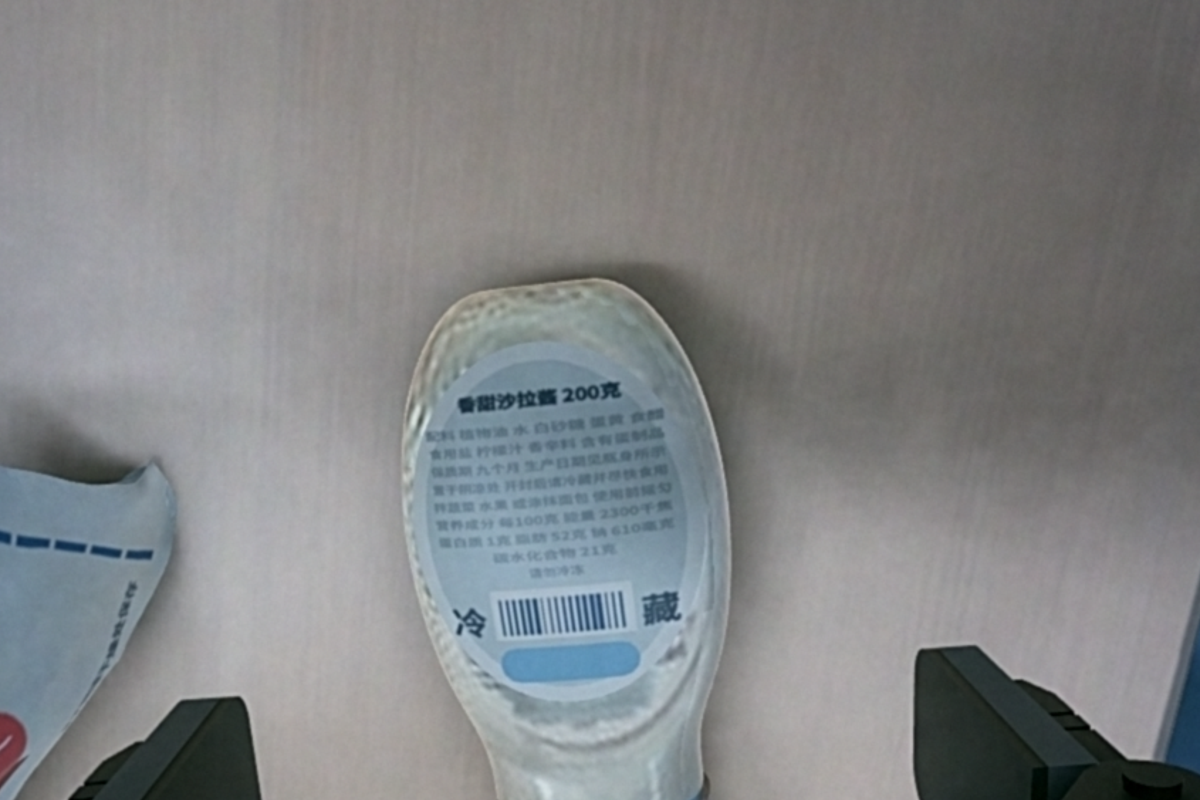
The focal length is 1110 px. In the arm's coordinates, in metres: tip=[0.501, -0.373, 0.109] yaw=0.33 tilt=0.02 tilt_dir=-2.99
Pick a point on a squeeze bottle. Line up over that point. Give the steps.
Squeeze bottle: at (594, 532)
Where the gripper would land: (590, 562)
Offset right in the image ≈ 0.001 m
Offset up in the image ≈ 0.006 m
Image right, in the arm's axes = (cos(yaw), sin(yaw)) = (cos(0.33), sin(0.33)) = (0.946, 0.324)
Image up, in the arm's axes = (-sin(yaw), cos(yaw)) = (-0.324, 0.946)
Move = offset right * image right + offset up * image up = 0.001 * (0.946, 0.324) + 0.006 * (-0.324, 0.946) = (-0.001, 0.006) m
New position = tip + move = (0.501, -0.373) + (-0.001, 0.006) = (0.500, -0.367) m
Distance to move = sqrt((-0.001)^2 + 0.006^2) = 0.006 m
Lined up to begin with (within 0.02 m)? 0.006 < 0.02, so yes
